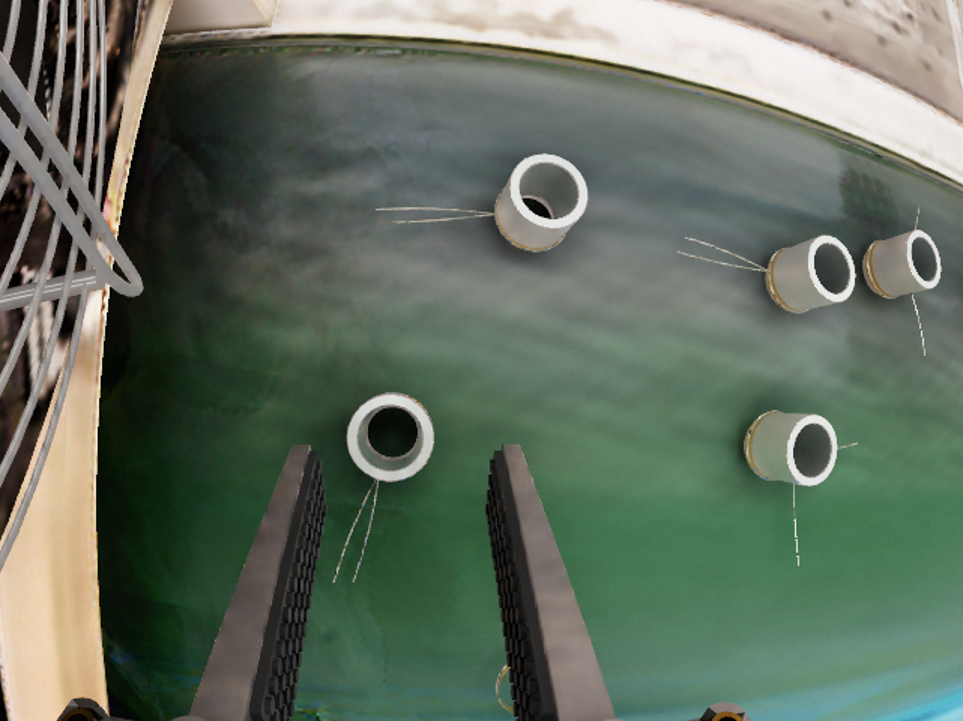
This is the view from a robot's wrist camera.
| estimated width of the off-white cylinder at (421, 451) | 2.5cm |
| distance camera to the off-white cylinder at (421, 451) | 16.4cm |
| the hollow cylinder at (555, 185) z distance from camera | 17.7cm |
